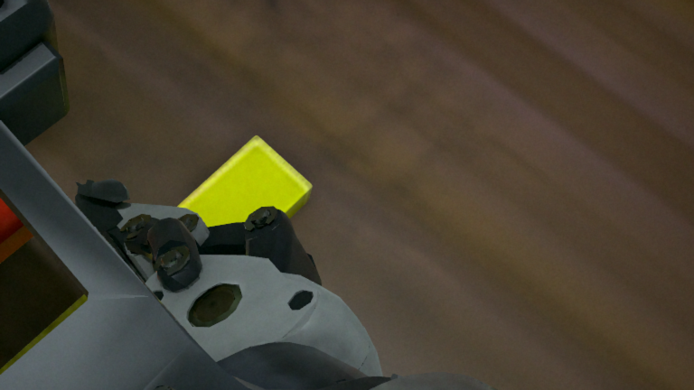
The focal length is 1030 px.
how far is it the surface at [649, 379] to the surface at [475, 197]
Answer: That's roughly 90 mm.
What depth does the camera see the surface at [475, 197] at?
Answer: Looks like 384 mm.
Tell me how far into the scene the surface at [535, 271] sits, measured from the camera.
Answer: Maybe 376 mm.
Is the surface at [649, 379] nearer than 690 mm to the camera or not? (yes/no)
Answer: yes
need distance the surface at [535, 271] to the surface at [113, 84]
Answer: It comes to 171 mm.
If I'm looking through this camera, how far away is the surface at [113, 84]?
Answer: It's about 382 mm away.
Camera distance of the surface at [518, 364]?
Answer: Roughly 362 mm from the viewpoint.
